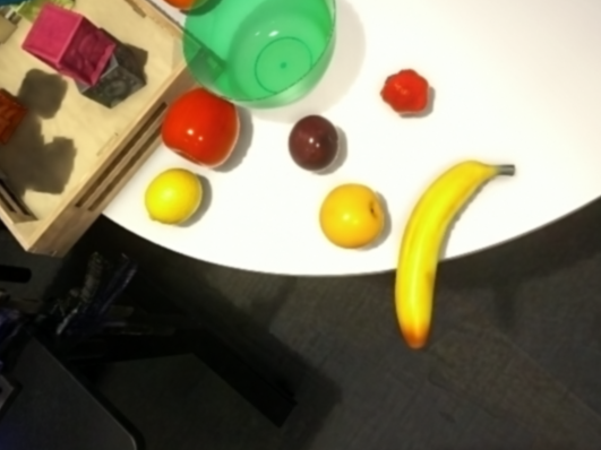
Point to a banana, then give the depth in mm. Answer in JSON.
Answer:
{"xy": [435, 198], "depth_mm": 445}

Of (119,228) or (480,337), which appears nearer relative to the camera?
(480,337)

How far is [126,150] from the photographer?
55.4 centimetres

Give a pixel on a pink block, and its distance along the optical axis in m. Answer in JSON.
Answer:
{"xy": [48, 37], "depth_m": 0.512}

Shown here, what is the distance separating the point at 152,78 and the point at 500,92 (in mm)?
383

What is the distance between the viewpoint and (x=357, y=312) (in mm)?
1223

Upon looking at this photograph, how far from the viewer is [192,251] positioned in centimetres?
54.6

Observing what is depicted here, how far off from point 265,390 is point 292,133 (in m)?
0.788

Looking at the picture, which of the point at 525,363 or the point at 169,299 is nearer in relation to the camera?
the point at 525,363

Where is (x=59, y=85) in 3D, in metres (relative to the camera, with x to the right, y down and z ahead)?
(-0.298, -0.173, 0.637)

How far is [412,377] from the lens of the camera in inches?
45.68

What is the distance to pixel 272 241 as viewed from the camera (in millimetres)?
522

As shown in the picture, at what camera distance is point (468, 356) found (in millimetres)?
1134

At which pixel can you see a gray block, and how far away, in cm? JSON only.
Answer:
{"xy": [112, 92], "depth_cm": 58.1}

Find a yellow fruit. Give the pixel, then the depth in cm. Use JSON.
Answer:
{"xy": [350, 222], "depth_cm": 44.5}

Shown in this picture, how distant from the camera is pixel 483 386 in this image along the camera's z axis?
1.114 m

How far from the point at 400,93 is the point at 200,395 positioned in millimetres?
1054

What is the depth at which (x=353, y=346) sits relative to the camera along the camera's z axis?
121.1cm

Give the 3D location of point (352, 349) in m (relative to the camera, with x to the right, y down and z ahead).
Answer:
(0.123, 0.294, 1.210)

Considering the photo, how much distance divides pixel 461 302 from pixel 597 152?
0.758 metres

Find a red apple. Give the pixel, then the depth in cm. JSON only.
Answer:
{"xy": [191, 126], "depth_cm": 49.1}

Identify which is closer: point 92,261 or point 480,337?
point 92,261

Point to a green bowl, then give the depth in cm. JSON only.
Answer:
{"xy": [288, 39], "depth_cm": 55.6}
